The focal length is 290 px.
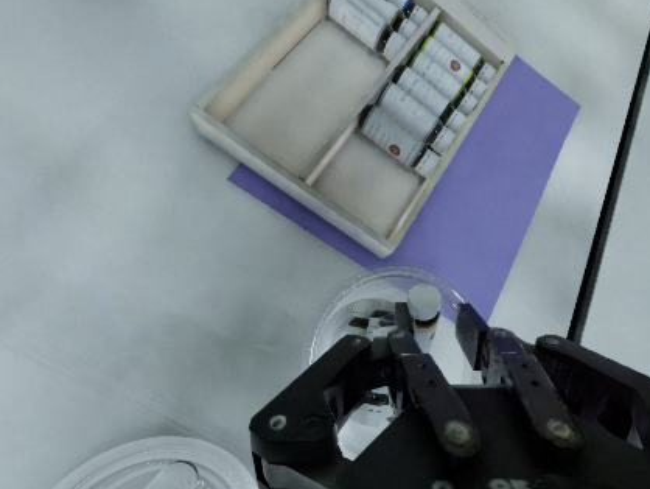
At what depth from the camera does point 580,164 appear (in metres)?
0.32

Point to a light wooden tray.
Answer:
(307, 89)

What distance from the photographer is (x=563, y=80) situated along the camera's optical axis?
0.36m

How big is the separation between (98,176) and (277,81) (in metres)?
0.16

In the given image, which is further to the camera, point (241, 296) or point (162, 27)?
point (162, 27)

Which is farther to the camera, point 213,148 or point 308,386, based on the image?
point 213,148

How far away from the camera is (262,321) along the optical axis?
23.1 centimetres

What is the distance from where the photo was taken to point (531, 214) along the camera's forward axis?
291mm

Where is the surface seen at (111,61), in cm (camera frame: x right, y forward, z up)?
(-15.4, 28.7, 13.1)

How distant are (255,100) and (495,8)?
32.7cm

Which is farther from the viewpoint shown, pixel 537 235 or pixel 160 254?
pixel 537 235

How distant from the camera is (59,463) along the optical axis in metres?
0.19

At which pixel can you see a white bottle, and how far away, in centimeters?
[395,22], 31.1 centimeters

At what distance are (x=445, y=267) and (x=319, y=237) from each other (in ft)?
0.39

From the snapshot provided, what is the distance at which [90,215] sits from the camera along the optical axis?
0.25 meters

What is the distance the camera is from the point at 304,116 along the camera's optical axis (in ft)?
0.96

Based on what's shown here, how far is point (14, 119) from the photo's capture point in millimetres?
263

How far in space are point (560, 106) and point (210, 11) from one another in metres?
0.38

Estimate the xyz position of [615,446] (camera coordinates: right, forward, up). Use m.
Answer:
(0.075, 0.055, -0.052)
